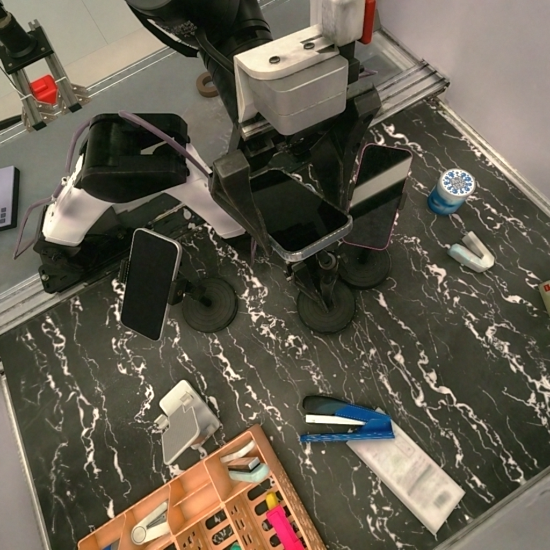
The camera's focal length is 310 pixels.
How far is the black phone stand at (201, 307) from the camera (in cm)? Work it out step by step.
True size ≈ 10.7 cm
Opposite edges: (197, 330), (208, 277)
Size in pixels = sqrt((208 - 197)^2 + (330 - 277)^2) = 54 px
Distance from the camera = focal length * true size / size in pixels = 310 * 10.7 / 54 = 61.4 cm
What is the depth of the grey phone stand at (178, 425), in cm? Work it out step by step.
True size ≈ 10.9 cm
Opposite edges: (159, 402), (197, 448)
Size in pixels = sqrt((197 - 159)^2 + (448 - 402)^2) = 60 px
Distance from the camera = focal length * true size / size in pixels = 310 * 10.9 / 60 = 56.3 cm
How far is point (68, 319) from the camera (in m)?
0.66
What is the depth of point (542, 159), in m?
0.66
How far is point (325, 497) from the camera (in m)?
0.51
